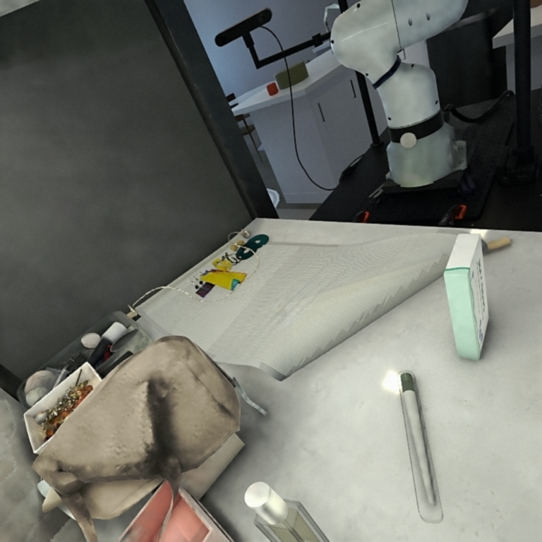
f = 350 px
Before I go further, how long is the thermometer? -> I'd guess 13.8 cm.
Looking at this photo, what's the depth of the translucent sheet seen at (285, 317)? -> It's roughly 48.9 cm from the lens.
